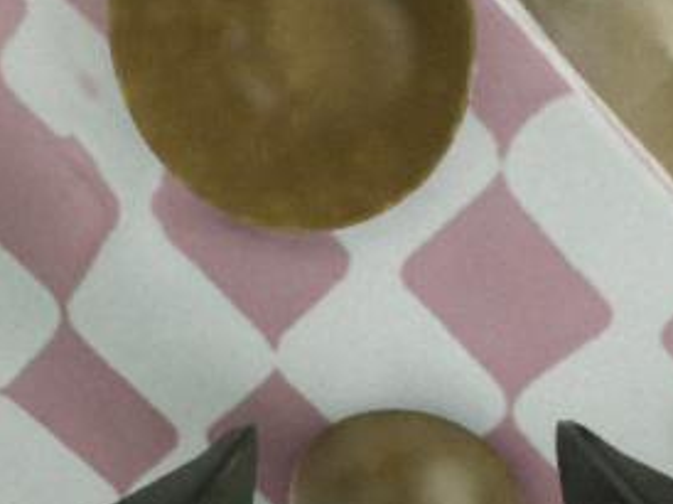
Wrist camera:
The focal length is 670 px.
- What depth would a depth sensor at the camera report for the brown bowl at pixel <313, 18>? Reply in plain English.
- It's about 0.259 metres away.
- What depth would a depth sensor at the camera report for point <585, 453>? Reply in plain English.
- It's about 0.157 metres away.
- What depth would a depth sensor at the camera report for point <460, 111>? Reply in plain English.
- It's about 0.208 metres away.
- What depth would a depth sensor at the camera report for point <404, 168>? Reply in plain English.
- It's about 0.235 metres away.
